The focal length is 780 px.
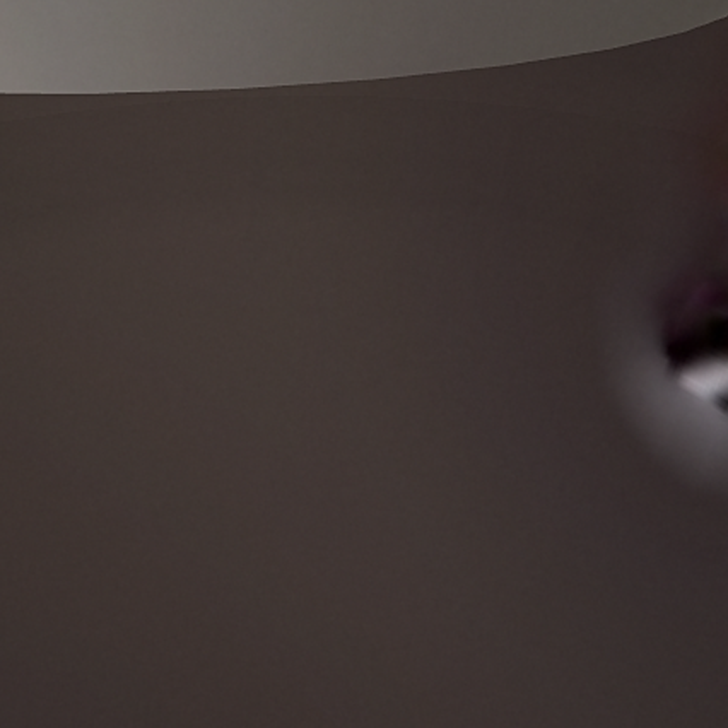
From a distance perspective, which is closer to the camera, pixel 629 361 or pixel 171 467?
pixel 629 361

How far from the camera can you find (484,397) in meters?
0.10

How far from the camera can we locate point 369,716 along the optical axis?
0.379 ft

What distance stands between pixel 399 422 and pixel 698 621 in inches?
1.72

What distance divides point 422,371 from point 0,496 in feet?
0.20

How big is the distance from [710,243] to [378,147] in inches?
1.59

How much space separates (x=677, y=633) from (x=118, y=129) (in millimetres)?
87

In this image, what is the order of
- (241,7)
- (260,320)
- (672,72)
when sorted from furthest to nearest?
(260,320), (672,72), (241,7)

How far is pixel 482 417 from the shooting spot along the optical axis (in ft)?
0.34

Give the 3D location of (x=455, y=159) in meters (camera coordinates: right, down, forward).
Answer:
(0.011, -0.025, 0.099)

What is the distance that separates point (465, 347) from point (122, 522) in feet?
0.19

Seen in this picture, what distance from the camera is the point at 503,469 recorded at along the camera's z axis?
0.10 metres

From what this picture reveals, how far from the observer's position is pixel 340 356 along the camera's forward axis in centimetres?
10.9

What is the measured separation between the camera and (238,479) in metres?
0.12

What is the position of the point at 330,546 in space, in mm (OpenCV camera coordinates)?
(-5, 28, 117)

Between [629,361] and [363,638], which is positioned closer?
[629,361]

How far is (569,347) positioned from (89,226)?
0.204ft

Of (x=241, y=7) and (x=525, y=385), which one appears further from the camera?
(x=525, y=385)

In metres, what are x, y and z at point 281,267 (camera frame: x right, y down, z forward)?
(-0.011, -0.013, 0.106)

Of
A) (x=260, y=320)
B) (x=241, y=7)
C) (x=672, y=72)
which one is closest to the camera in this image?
(x=241, y=7)

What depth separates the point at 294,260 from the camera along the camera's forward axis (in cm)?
10.5

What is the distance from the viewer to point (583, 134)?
0.293ft

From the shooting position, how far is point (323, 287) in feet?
0.35
